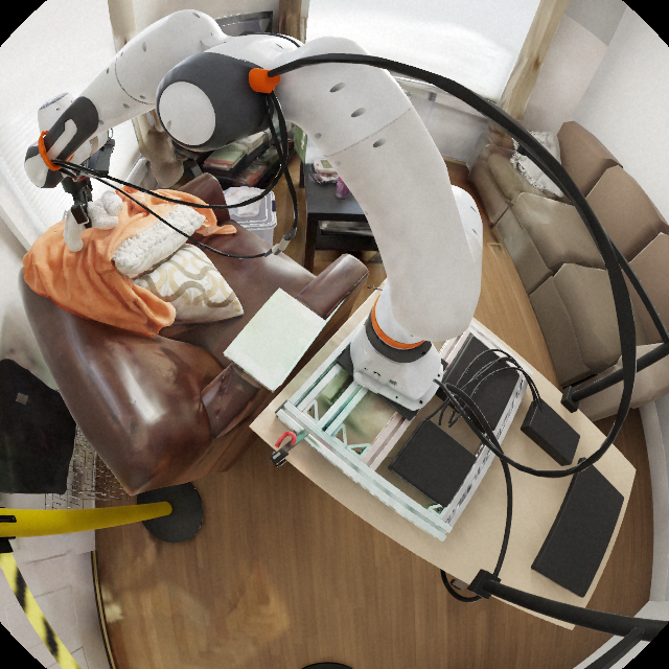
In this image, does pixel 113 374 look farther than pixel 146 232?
No

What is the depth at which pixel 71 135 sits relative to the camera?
236 mm

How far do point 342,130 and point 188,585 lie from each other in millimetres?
1631

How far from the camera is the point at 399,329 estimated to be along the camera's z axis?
0.474 meters

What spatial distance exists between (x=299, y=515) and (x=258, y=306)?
90.3 centimetres

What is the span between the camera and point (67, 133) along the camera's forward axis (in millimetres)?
231

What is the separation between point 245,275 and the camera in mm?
1061

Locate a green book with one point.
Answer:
(281, 332)

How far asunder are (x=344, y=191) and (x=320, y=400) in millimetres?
1074

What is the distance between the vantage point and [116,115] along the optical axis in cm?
24.7

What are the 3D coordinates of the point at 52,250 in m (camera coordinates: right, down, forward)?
(-0.789, -0.236, 0.568)

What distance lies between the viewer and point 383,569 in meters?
1.073

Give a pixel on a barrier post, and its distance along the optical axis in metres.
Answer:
(172, 506), 1.058 metres

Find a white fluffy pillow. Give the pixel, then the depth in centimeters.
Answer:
(153,251), 67.2 centimeters

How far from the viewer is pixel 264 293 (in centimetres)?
104.3

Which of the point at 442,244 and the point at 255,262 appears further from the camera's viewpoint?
the point at 255,262

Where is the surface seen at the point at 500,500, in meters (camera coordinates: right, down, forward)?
(0.404, 0.404, 0.588)

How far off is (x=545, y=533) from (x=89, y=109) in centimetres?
123.2

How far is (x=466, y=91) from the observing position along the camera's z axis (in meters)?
0.118

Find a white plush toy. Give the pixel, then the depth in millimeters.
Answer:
(110, 208), 572 millimeters
